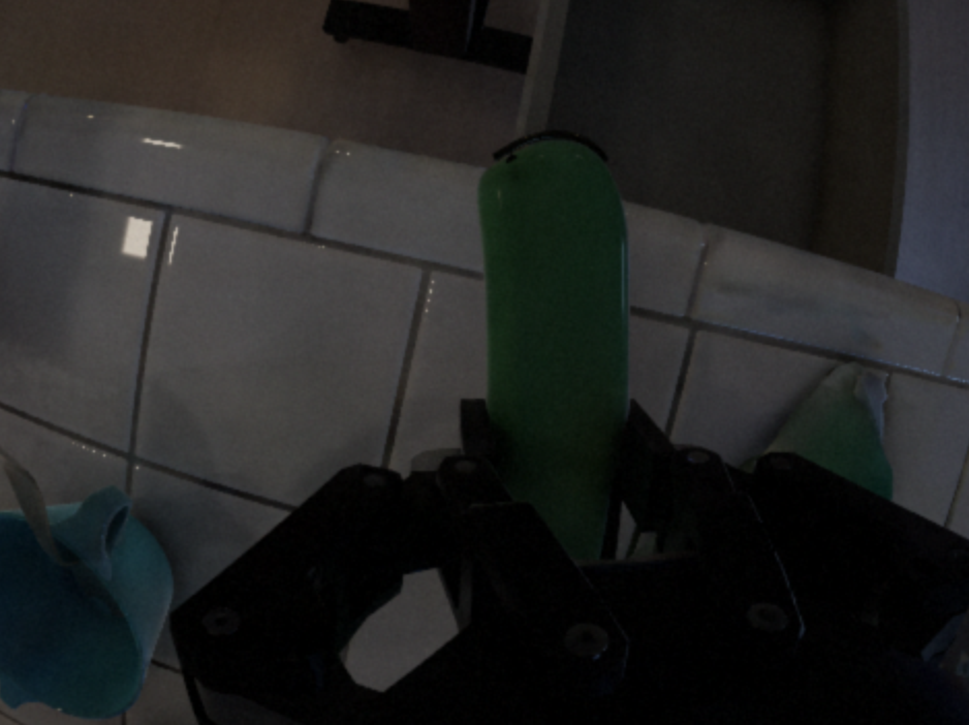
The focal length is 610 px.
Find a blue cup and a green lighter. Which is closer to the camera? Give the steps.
Blue cup: at (83, 655), depth ≈ 21.1 cm
Green lighter: at (527, 228), depth ≈ 14.2 cm
Depths: 14.2 < 21.1
Answer: green lighter
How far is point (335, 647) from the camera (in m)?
0.071
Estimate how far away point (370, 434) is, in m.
0.237
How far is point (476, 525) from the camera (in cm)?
9.1
